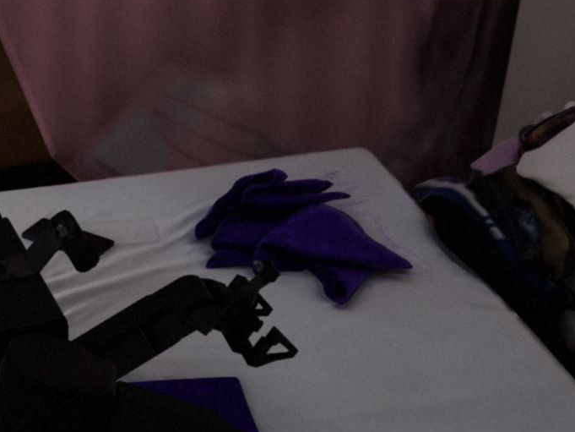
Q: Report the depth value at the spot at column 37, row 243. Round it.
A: about 2.3 meters
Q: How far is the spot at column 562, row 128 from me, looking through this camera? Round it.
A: about 3.5 meters
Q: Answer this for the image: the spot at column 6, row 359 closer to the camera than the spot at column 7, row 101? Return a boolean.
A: true
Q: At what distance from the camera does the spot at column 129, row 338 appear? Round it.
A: about 2.7 meters
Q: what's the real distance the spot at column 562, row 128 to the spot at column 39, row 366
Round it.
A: about 1.6 meters
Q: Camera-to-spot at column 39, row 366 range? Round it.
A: about 2.1 meters
